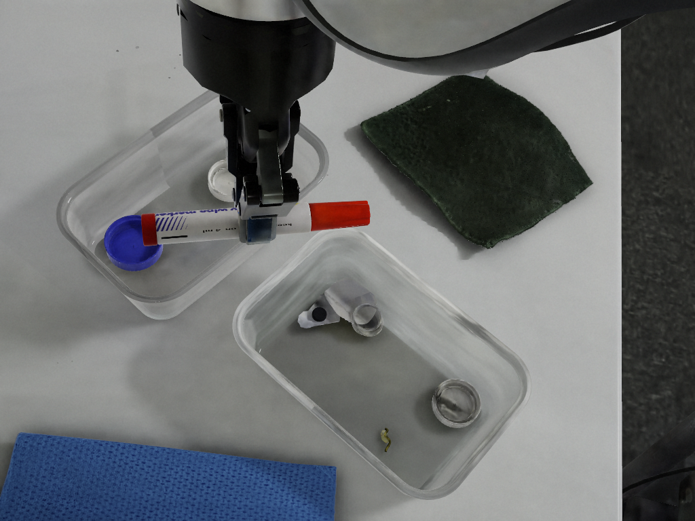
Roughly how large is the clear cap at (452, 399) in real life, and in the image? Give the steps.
Actual size ~ 3.2 cm
Edge pixels: (438, 385), (473, 420)
Apparent size = sqrt((473 - 438)**2 + (420 - 385)**2) = 49 px
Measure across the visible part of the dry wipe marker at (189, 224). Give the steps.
Actual size ~ 1.8 cm
Edge pixels: (189, 210), (191, 242)
Apparent size = sqrt((191 - 189)**2 + (242 - 210)**2) = 32 px
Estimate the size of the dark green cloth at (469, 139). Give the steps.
Actual size ~ 14.4 cm
Edge pixels: (422, 90), (544, 219)
Apparent size = sqrt((544 - 422)**2 + (219 - 90)**2) = 178 px
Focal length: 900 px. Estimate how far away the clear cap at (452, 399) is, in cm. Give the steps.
Depth = focal length * actual size / apparent size = 900 * 3.2 / 49 = 58.8 cm
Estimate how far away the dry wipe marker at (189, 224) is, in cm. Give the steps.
Depth = focal length * actual size / apparent size = 900 * 1.8 / 32 = 50.6 cm
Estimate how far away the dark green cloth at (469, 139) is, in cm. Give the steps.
Depth = focal length * actual size / apparent size = 900 * 14.4 / 178 = 72.8 cm
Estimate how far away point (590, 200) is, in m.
0.698
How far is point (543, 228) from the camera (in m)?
0.680
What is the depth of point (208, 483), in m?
0.542
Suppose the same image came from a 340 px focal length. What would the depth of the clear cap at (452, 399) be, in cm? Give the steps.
Depth = focal length * actual size / apparent size = 340 * 3.2 / 49 = 22.2 cm
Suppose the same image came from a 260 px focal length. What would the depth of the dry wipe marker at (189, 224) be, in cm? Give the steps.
Depth = focal length * actual size / apparent size = 260 * 1.8 / 32 = 14.6 cm
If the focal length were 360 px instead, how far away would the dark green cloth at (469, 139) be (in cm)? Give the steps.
Depth = focal length * actual size / apparent size = 360 * 14.4 / 178 = 29.1 cm
